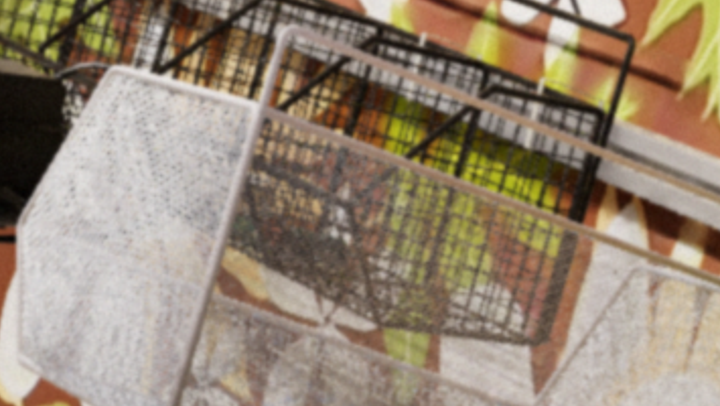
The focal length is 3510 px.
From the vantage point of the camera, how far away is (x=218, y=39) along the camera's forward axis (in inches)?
80.61

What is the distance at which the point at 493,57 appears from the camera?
188.9cm

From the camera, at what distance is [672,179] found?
1296mm

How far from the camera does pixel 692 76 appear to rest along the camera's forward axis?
1.751 m

